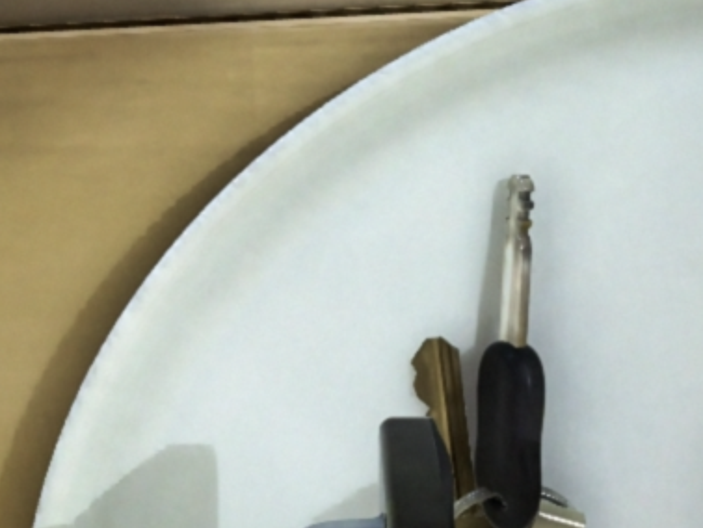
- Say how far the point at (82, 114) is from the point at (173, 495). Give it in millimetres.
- 70 mm
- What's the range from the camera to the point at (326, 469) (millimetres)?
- 220 mm
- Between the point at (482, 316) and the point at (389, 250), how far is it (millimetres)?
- 20 mm
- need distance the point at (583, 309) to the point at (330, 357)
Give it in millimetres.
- 45 mm
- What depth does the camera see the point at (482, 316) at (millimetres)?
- 211 mm
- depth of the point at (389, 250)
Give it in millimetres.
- 209 mm
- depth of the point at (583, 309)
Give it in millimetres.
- 210 mm
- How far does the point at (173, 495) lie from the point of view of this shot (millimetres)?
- 222 mm
